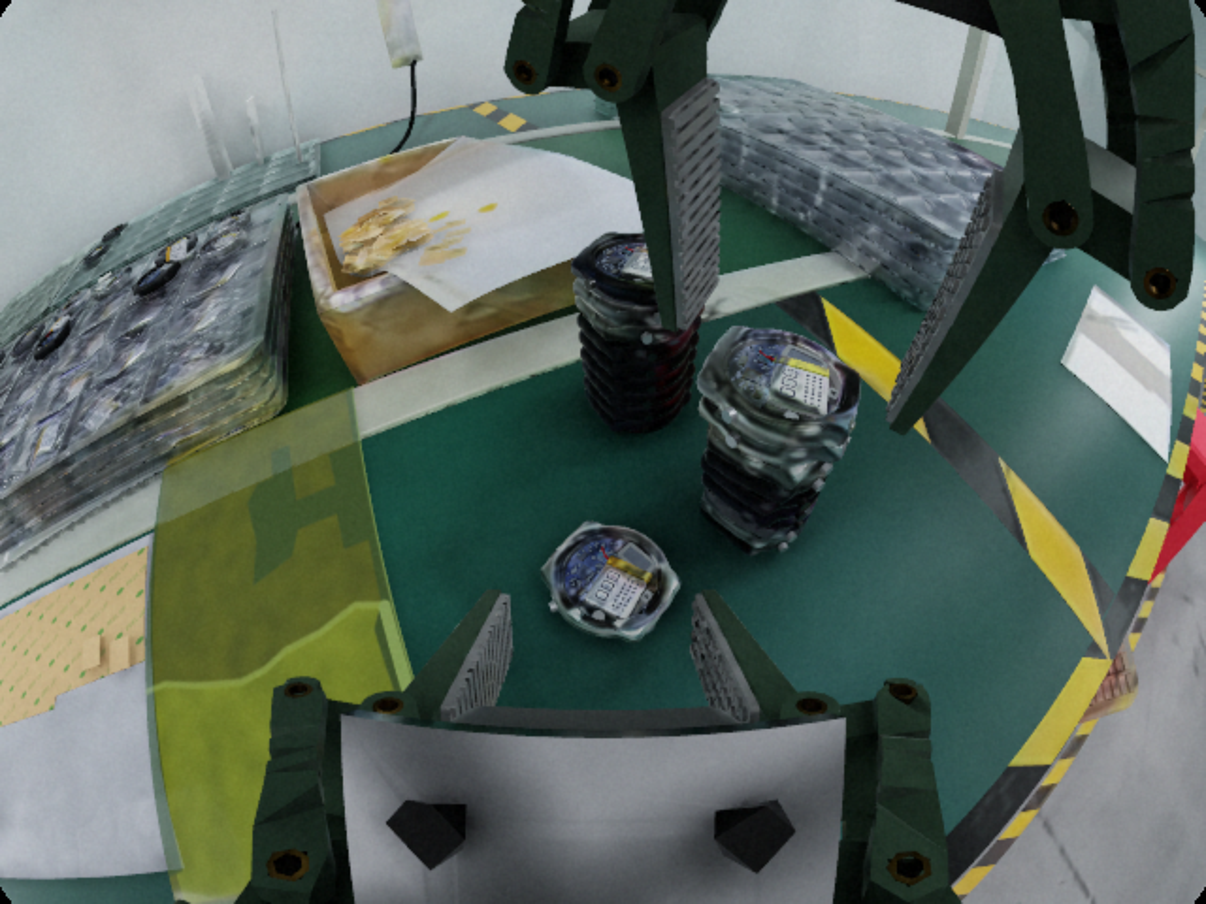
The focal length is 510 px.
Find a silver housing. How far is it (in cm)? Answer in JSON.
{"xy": [628, 605], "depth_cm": 17.6}
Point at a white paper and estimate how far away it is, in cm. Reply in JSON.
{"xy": [536, 219], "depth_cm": 27.4}
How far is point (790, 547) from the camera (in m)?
0.20
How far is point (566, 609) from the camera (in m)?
0.17
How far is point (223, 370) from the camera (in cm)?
21.1
